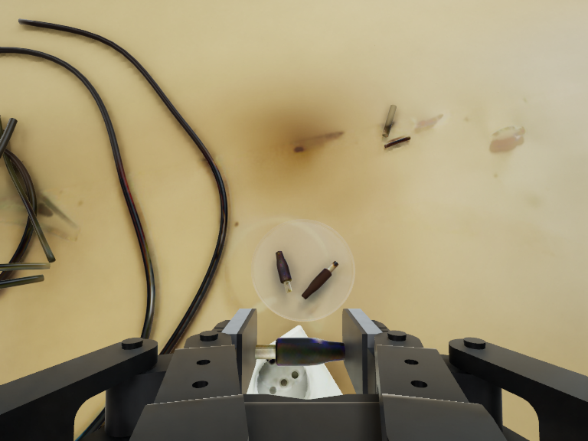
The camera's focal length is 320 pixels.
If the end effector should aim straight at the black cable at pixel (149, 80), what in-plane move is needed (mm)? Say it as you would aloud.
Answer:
left: one hundred sixty-nine millimetres and up: two hundred nineteen millimetres
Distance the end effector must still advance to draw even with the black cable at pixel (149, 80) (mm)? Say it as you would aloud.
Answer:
two hundred thirty-five millimetres
